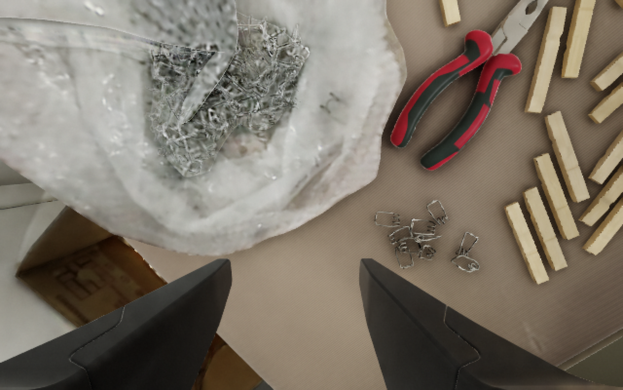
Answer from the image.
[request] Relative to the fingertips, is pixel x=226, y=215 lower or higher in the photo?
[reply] higher
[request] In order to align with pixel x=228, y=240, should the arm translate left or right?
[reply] left
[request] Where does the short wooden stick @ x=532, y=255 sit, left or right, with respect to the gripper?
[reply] right
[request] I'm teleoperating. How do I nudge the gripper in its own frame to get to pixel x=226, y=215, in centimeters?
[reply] 6.1cm left, 1.5cm down and 10.2cm forward
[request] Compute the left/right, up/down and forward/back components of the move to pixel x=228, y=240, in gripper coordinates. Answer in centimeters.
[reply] 6.0cm left, 3.4cm down and 9.9cm forward
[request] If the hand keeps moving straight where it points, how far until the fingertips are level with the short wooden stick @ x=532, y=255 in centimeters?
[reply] approximately 10.5cm
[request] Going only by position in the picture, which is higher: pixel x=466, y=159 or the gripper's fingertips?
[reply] pixel x=466, y=159
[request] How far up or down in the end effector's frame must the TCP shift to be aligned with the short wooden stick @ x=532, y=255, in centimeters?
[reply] 5.1cm down
